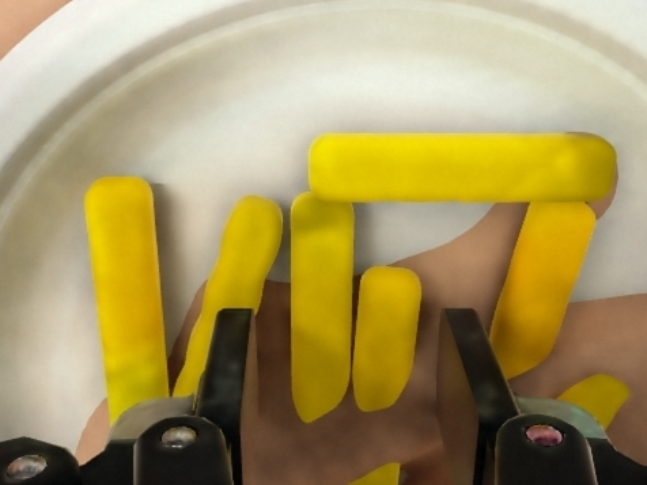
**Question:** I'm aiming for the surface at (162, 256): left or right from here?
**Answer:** left

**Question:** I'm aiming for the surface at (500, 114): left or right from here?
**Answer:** right

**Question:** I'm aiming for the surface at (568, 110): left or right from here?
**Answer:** right

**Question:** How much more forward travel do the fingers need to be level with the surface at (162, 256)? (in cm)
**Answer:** 0.9 cm

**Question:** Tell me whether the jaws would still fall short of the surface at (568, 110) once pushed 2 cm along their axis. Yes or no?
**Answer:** no

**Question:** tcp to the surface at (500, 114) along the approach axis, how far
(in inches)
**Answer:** 0.4 in

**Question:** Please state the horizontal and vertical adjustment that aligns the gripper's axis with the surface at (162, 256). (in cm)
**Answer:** left: 3.5 cm, then up: 1.6 cm

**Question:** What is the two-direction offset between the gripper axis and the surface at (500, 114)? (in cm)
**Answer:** right: 2.7 cm, then up: 4.3 cm

